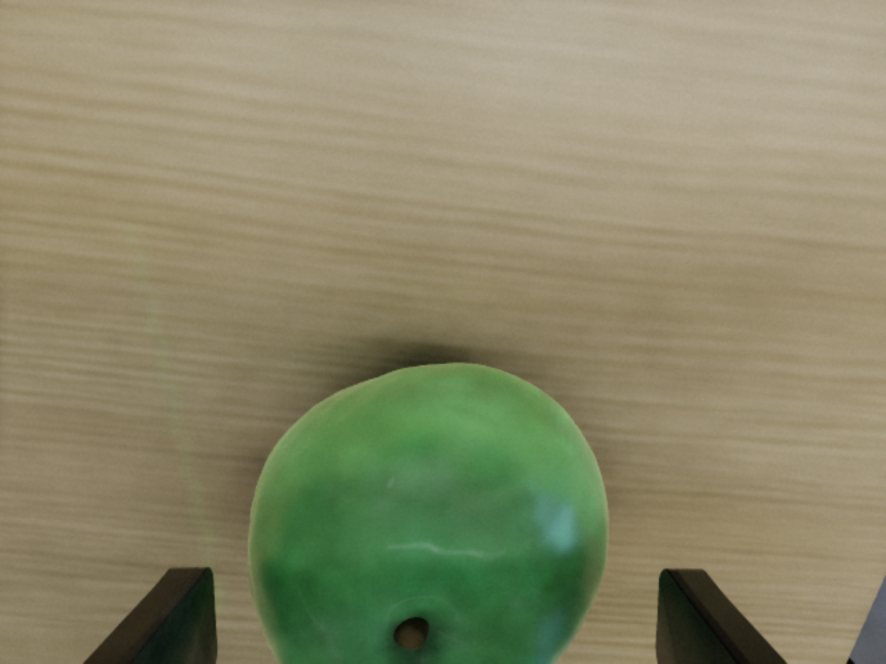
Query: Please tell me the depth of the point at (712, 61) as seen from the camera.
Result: 13.7 cm
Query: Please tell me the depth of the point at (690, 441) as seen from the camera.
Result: 17.0 cm
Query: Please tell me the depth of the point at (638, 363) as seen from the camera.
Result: 16.2 cm
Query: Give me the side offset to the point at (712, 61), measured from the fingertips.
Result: 6.2 cm right
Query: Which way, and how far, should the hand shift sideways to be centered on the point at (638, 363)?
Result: 5.3 cm right
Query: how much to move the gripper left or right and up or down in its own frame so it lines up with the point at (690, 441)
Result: 7.0 cm right, 1.5 cm up
